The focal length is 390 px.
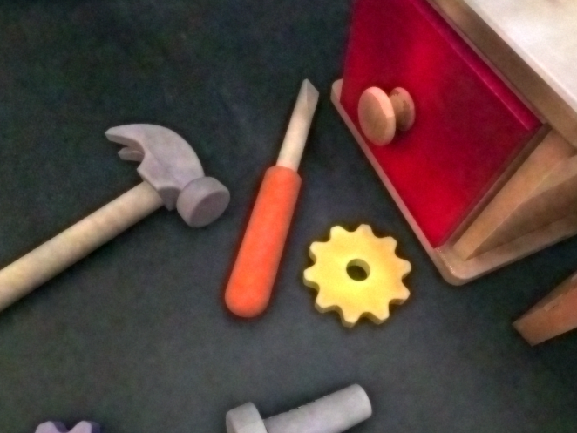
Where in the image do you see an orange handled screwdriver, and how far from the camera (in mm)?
[274,204], 197 mm

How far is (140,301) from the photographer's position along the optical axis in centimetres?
19.3

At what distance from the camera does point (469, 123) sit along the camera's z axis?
14.1 cm

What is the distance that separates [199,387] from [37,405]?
68mm

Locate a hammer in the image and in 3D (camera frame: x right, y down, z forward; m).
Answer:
[172,172], at (-0.058, -0.022, 0.203)

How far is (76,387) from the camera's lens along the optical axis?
0.569 ft

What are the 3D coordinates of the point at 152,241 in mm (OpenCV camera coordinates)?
(-71, 14, 210)

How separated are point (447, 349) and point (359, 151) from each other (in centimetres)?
12.5

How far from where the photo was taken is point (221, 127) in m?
0.250

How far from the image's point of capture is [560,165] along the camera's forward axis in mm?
125

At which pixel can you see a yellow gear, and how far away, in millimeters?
[348, 301], 183 millimeters

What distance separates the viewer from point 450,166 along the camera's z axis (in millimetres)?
160

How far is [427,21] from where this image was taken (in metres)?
0.146

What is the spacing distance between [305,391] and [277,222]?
3.13 inches

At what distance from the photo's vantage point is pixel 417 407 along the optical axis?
16.8 cm

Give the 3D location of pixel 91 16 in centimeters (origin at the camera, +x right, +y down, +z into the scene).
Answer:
(-14.6, -14.9, 30.5)

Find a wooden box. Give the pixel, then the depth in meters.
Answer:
[566,28], 0.121 meters

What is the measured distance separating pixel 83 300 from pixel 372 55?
18.5cm
